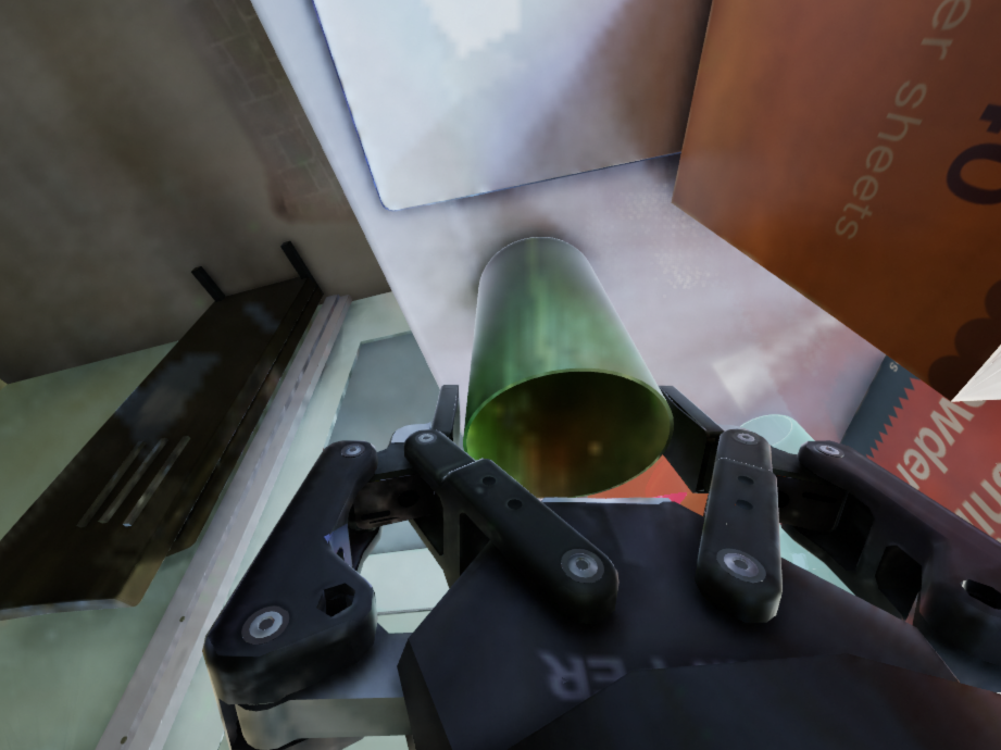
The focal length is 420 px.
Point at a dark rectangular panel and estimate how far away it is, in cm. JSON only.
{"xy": [108, 534], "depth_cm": 67.0}
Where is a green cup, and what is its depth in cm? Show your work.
Pixel: (570, 430)
Opposite edges: (481, 275), (602, 492)
Size in pixels = sqrt((602 - 481)^2 + (492 - 275)^2) = 248 px
Actual size ≈ 10.5 cm
Distance from the camera = focal length * actual size / size in pixels = 420 * 10.5 / 248 = 17.8 cm
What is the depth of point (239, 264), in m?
1.228
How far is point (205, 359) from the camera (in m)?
1.022
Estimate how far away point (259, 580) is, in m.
0.070
